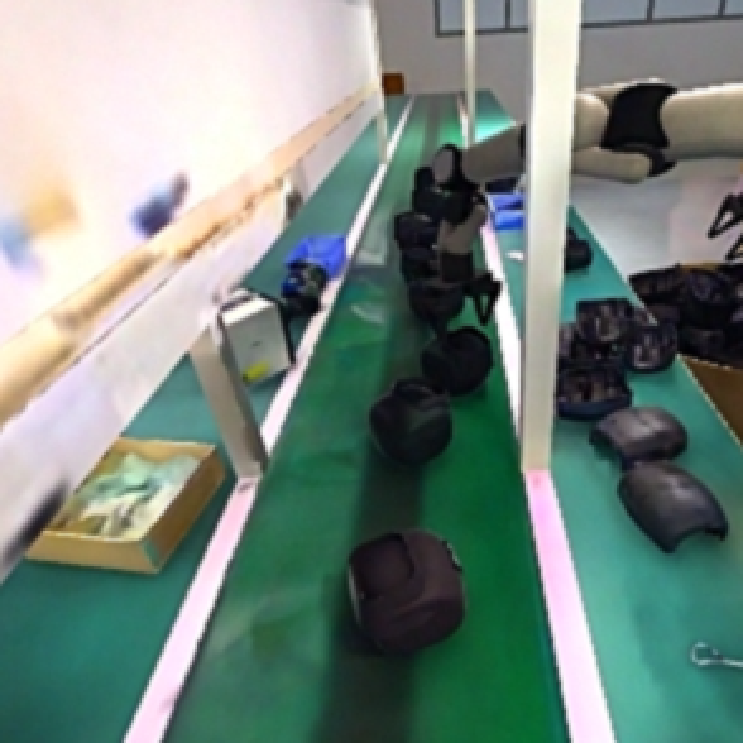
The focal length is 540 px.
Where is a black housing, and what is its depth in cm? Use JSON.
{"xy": [425, 595], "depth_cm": 53.2}
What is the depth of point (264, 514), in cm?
76.0
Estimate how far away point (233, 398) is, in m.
0.733
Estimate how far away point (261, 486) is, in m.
0.808
